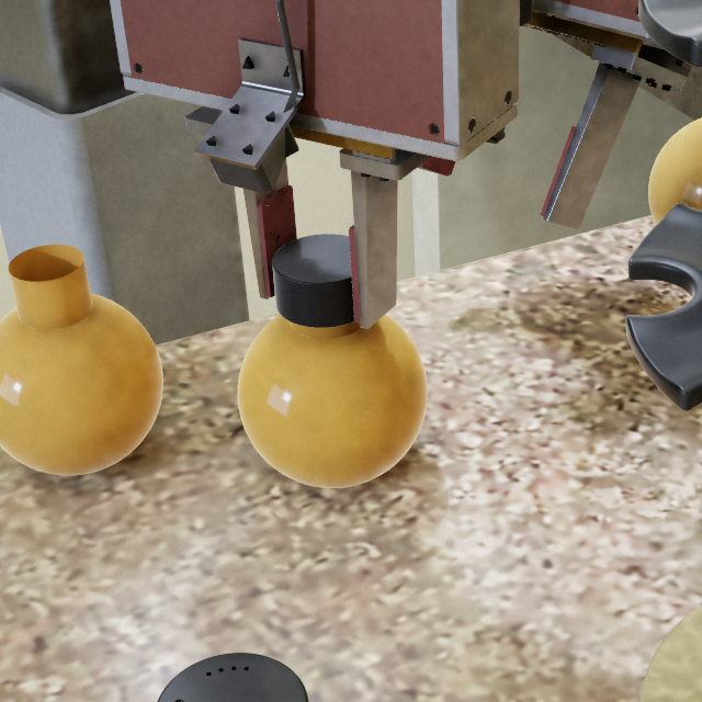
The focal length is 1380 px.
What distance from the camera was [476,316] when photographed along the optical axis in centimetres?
70.7

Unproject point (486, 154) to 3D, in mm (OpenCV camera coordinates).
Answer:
(168, -244, 1714)

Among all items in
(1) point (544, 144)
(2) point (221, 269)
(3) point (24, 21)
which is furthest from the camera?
(1) point (544, 144)

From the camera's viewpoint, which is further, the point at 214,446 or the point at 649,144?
the point at 649,144

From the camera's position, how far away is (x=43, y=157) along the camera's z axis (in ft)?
3.19

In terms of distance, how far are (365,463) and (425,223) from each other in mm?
1231

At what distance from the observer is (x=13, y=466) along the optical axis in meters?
0.62

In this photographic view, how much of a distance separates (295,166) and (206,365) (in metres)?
1.05

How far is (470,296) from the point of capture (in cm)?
72.4

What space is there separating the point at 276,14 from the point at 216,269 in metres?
0.60

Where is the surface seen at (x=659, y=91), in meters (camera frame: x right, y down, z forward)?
(0.265, -0.223, 1.187)

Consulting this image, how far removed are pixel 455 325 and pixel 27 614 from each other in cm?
26.8

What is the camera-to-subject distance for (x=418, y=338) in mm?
693

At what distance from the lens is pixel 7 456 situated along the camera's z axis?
628mm

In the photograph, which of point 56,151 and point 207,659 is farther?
point 56,151

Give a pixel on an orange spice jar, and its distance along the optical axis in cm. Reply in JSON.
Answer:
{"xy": [301, 394], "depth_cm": 55.5}

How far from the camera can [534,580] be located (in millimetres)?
541

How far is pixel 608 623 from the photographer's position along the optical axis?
0.52 metres
